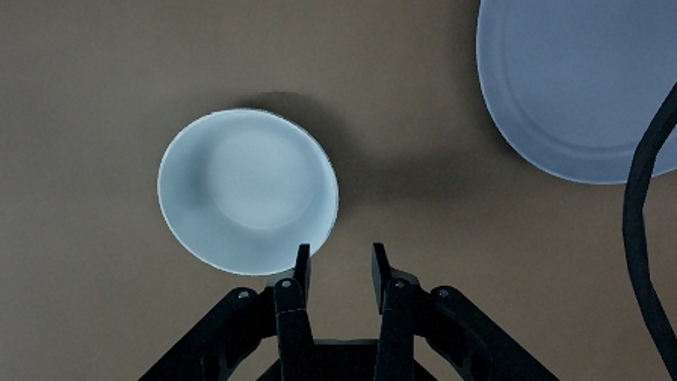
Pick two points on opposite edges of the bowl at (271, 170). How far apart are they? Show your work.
Physical size ≈ 12.1 cm
Edge pixels: (157, 191), (338, 191)
Size in pixels = 338 - 157 = 181 px
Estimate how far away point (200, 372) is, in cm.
10.4
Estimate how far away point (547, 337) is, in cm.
31.4
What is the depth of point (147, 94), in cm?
23.0
